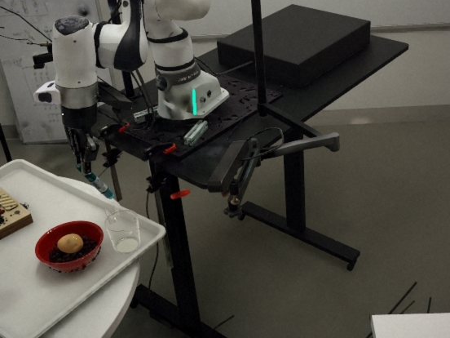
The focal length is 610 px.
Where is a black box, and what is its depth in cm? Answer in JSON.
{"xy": [309, 53], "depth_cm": 201.3}
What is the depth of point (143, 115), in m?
1.844
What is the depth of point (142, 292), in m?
2.341
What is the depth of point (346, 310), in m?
2.292
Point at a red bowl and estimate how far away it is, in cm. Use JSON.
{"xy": [59, 231], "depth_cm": 155.5}
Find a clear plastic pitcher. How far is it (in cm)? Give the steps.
Position in the image: (125, 242)
Edge pixels: (120, 209), (124, 253)
Size in pixels = √((124 - 120)² + (253 - 209)²) = 44 px
Physical size ≈ 11.0 cm
Distance = focal length × physical size / size in pixels = 610 × 11.0 / 44 = 152.5 cm
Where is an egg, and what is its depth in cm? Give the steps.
Position in the image: (77, 243)
Edge pixels: (59, 249), (81, 238)
Size in pixels = √((81 - 59)² + (249 - 238)²) = 25 px
Physical size ≈ 5.7 cm
Distance = focal length × physical size / size in pixels = 610 × 5.7 / 25 = 139.1 cm
